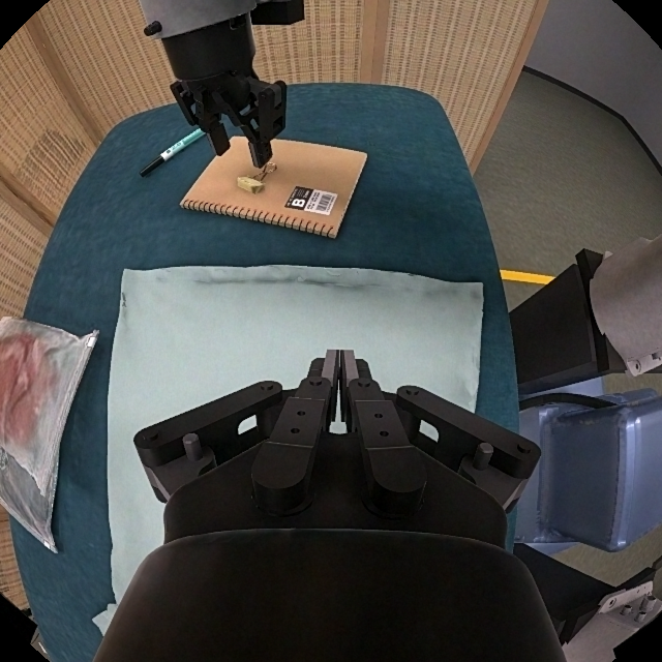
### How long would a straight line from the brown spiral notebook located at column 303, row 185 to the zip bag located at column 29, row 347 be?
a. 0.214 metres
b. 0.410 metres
b

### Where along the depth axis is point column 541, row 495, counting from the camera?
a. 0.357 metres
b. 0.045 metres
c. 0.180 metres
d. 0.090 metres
a

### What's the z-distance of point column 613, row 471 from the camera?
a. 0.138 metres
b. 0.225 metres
b

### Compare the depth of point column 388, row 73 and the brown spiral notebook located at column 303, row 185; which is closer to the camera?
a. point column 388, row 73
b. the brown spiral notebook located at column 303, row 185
b

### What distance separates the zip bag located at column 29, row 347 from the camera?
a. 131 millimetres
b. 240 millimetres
b

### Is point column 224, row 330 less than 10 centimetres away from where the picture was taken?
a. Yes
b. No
b

